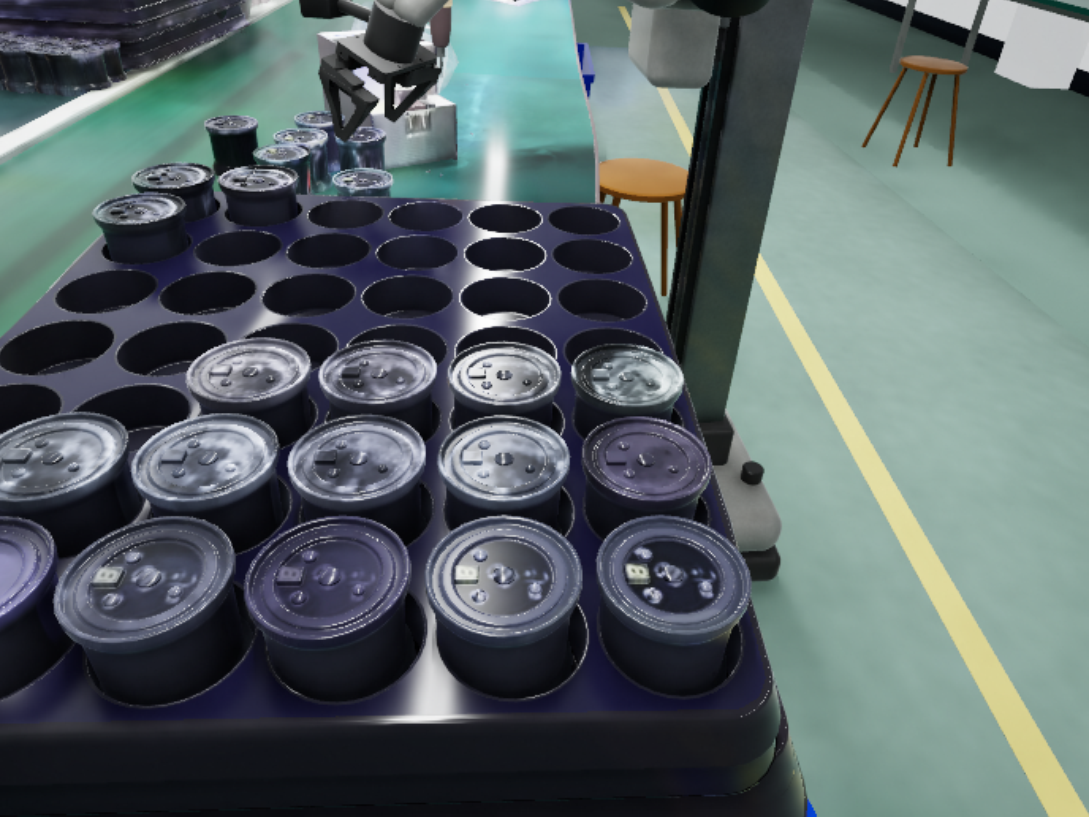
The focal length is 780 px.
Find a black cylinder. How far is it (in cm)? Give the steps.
Pixel: (260, 190)
Opposite edges: (225, 195), (295, 195)
Span in pixels = 295 - 225 = 70 px
Real span ≈ 6.2 cm
Depth = focal length * real span / span in pixels = 780 * 6.2 / 70 = 69.1 cm
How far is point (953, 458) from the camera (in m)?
1.88
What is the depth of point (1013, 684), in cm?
135.8
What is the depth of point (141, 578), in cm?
34.1
